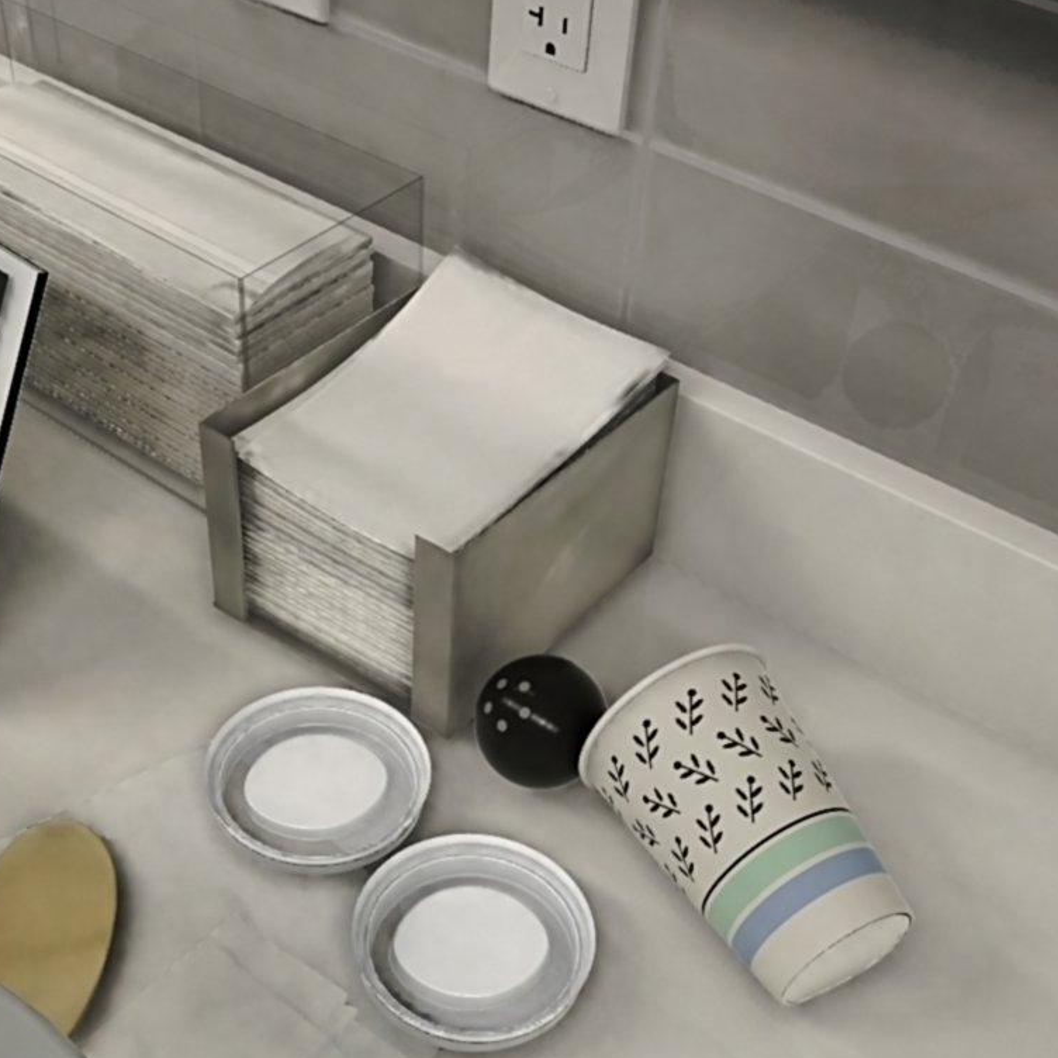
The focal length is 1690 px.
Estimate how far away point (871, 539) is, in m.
0.740
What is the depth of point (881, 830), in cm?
71.1
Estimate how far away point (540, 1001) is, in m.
0.643
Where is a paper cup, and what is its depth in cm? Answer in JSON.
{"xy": [681, 729], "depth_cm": 65.3}
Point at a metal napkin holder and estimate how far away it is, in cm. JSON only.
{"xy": [547, 577], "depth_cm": 74.3}
